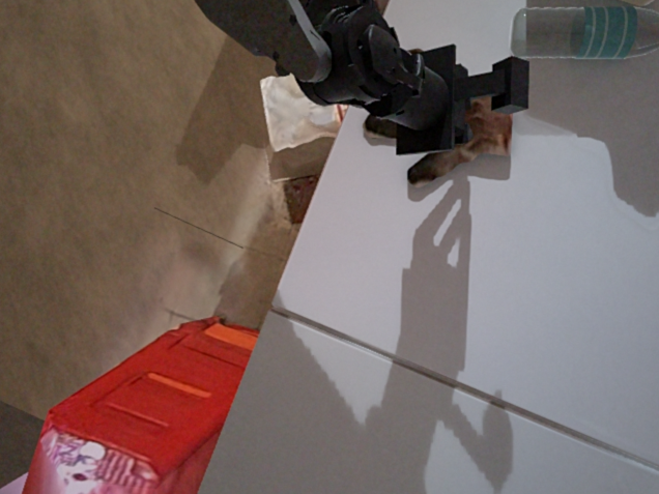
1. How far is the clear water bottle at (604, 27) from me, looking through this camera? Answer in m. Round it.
0.43
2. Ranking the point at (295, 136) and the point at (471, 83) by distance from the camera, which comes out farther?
point at (295, 136)
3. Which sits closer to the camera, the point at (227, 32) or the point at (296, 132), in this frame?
point at (227, 32)
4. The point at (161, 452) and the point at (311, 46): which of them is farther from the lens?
point at (161, 452)
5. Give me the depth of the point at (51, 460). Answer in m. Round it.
0.86
